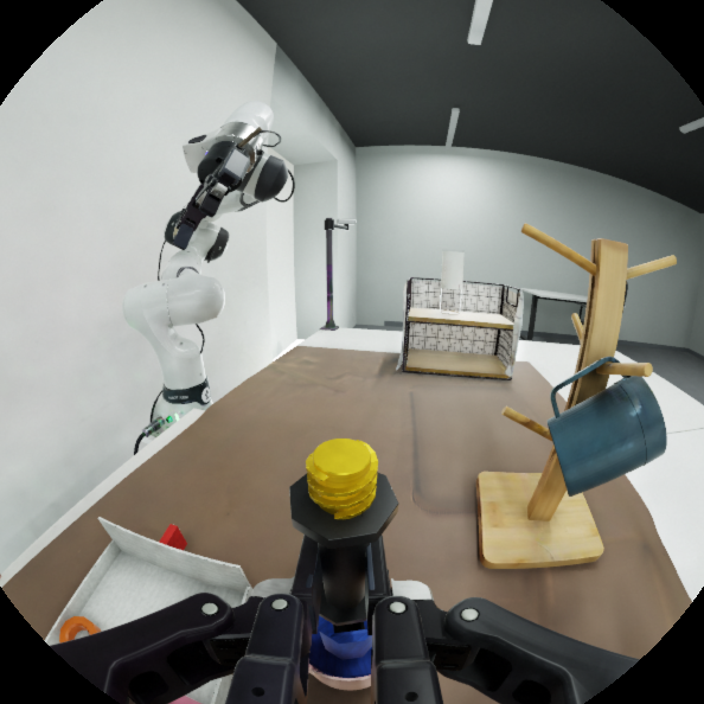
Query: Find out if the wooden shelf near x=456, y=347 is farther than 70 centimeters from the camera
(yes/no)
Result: yes
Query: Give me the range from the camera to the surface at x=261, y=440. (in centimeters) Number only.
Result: 47.6
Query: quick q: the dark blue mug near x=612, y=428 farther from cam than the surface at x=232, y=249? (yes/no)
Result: no
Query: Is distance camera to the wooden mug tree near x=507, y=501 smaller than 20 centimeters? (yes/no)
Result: no
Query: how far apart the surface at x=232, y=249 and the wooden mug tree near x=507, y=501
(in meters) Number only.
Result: 1.584
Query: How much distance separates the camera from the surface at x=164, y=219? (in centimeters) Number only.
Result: 92.8
